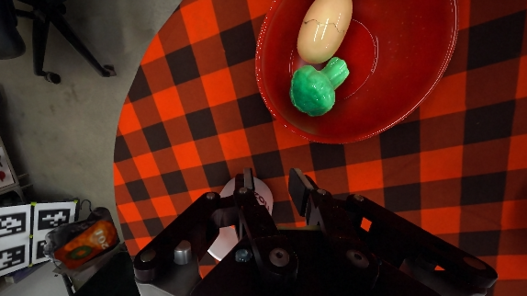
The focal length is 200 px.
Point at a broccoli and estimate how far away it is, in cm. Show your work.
Pixel: (316, 103)
Edge pixels: (295, 72), (334, 91)
Apparent size = sqrt((334 - 295)^2 + (91 - 72)^2) = 43 px
Real size: about 4.4 cm
Distance = focal length * real size / apparent size = 200 * 4.4 / 43 = 20.5 cm
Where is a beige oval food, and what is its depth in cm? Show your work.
Pixel: (320, 12)
Edge pixels: (311, 5), (350, 18)
Apparent size = sqrt((350 - 311)^2 + (18 - 5)^2) = 41 px
Real size: about 3.9 cm
Distance = focal length * real size / apparent size = 200 * 3.9 / 41 = 19.0 cm
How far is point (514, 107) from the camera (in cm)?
20.8
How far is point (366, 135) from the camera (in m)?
0.20
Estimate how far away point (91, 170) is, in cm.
138.7
